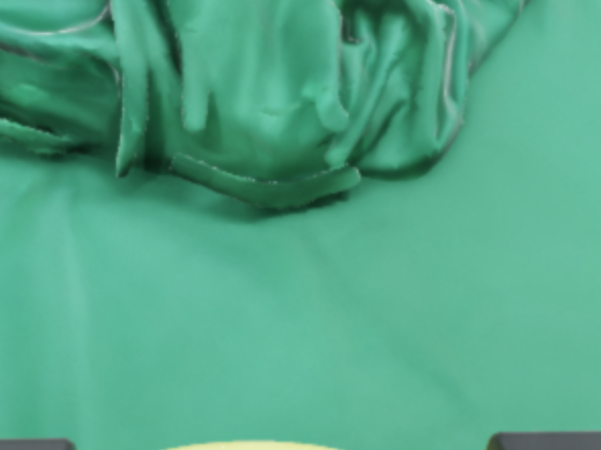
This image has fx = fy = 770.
Please report the distance between the lens and point (492, 163). Report lengths in inches. Just the number.
14.3

Measure how far point (534, 100) and point (492, 163) are from each other. Report lengths in inches. Just the number.
1.9

please estimate depth for point (208, 259)
Report lengths in inches. Just the number.
12.4

Point (463, 68) closer than point (29, 37)? Answer yes or no.
no

which is deeper point (520, 43) or point (465, 233)
point (520, 43)

